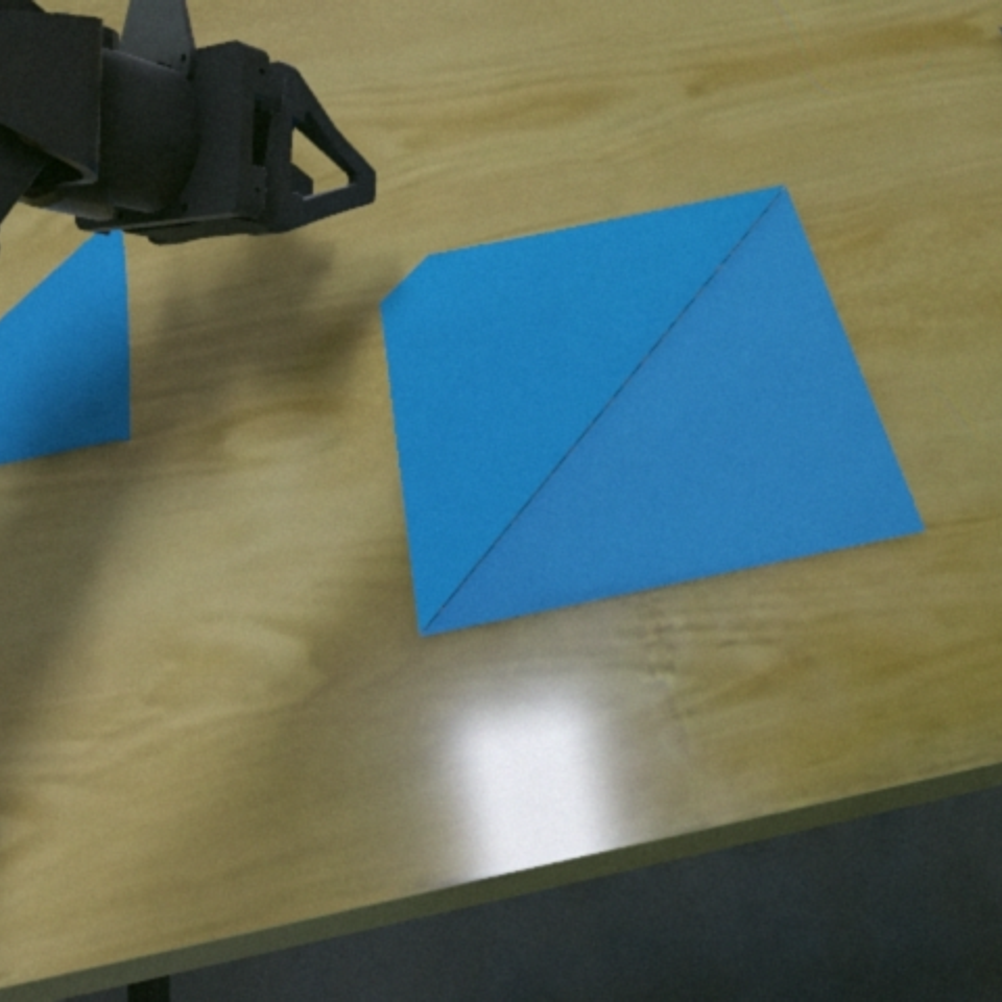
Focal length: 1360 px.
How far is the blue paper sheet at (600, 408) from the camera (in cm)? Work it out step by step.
Actual size ≈ 20.7 cm
Edge pixels: (399, 451), (853, 355)
Size in the image = √((853 − 399)² + (451 − 355)²) = 464 px
Depth = focal length × actual size ÷ size in the image = 1360 × 20.7 ÷ 464 = 60.7 cm
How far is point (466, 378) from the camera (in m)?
0.617
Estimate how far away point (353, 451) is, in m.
0.600
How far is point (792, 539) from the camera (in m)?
0.560
